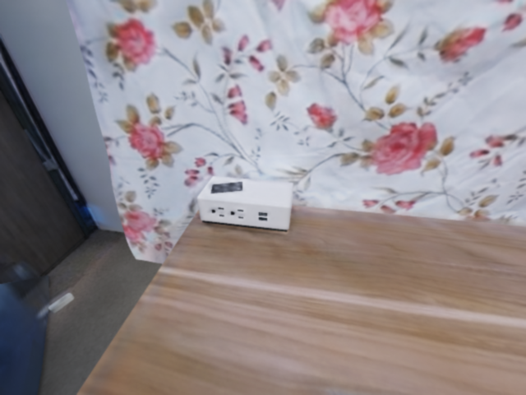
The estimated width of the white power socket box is 8 cm.
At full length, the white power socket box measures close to 14 cm.
